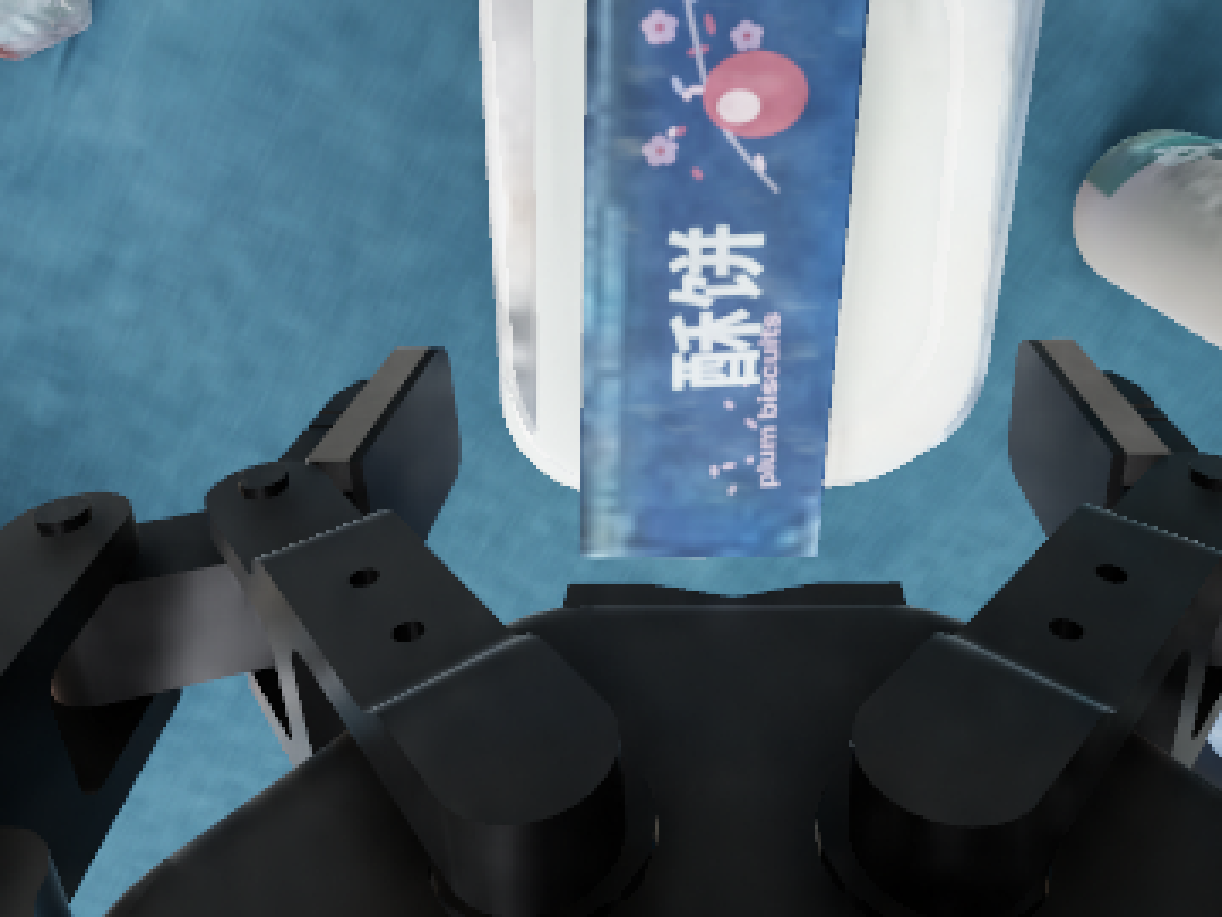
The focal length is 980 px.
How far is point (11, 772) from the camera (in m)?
0.080
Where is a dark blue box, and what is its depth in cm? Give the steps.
Position in the image: (711, 73)
Edge pixels: (584, 149), (855, 152)
Apparent size = √((855 − 584)² + (152 − 149)²) = 271 px
Actual size ≈ 5.8 cm
Distance from the camera = focal length × actual size / apparent size = 980 × 5.8 / 271 = 21.0 cm
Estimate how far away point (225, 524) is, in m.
0.099
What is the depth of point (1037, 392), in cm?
13.6
